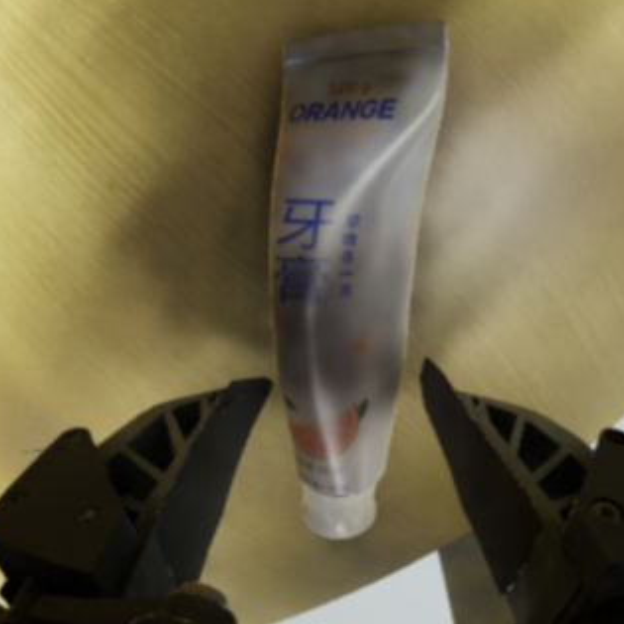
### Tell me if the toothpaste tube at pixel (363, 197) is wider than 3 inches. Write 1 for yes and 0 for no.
0

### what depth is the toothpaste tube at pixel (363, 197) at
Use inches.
Roughly 3.6 inches.

